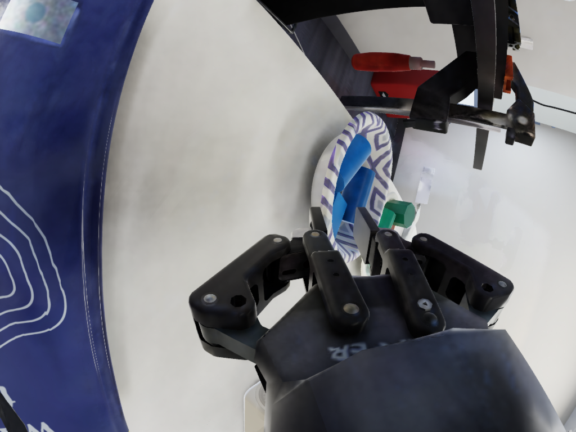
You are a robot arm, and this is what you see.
[INFO] farther item, the spot at pixel (x=405, y=306) vs the spot at pixel (x=511, y=112): The spot at pixel (x=511, y=112)
[INFO] depth at the spot at pixel (x=305, y=306): 3 in
[INFO] lens-to-spot at pixel (x=111, y=305) distance: 5 in
[INFO] which nearer the spot at pixel (x=270, y=353) vs the spot at pixel (x=281, y=175): The spot at pixel (x=270, y=353)
